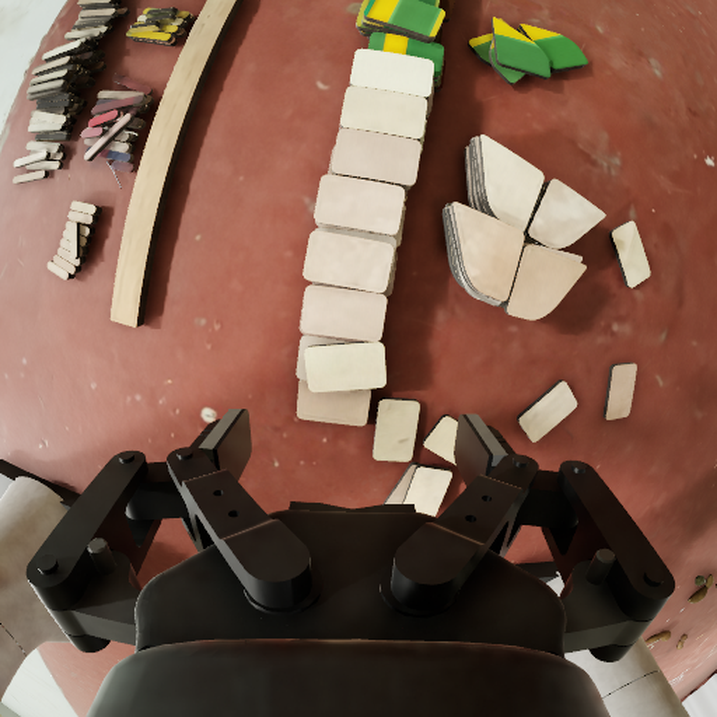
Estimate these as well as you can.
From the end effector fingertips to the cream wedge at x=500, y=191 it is 5.9 in.
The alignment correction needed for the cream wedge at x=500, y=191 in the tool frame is 3.2 in right and 4.4 in up.
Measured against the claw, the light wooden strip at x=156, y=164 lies left.
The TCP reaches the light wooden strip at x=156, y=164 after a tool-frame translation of 5.2 in left, 5.6 in up and 3.4 in forward.
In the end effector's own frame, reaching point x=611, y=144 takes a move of 7.8 in right, 6.9 in up and 3.9 in forward.
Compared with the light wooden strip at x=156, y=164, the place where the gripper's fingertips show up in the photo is lower.
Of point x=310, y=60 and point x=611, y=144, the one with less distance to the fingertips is point x=310, y=60.
